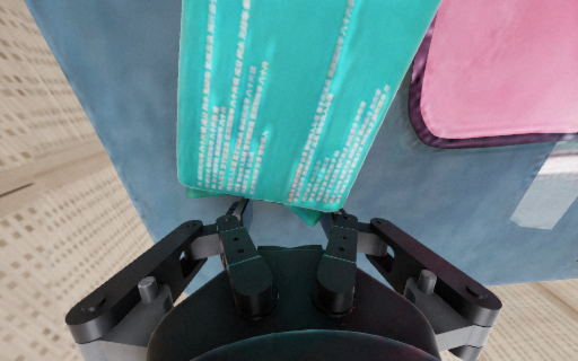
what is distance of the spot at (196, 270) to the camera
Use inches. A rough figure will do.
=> 4 inches
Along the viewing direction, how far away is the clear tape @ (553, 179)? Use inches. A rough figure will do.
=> 6 inches
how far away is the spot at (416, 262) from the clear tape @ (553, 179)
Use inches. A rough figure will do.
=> 8 inches
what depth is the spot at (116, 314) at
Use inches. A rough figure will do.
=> 2 inches
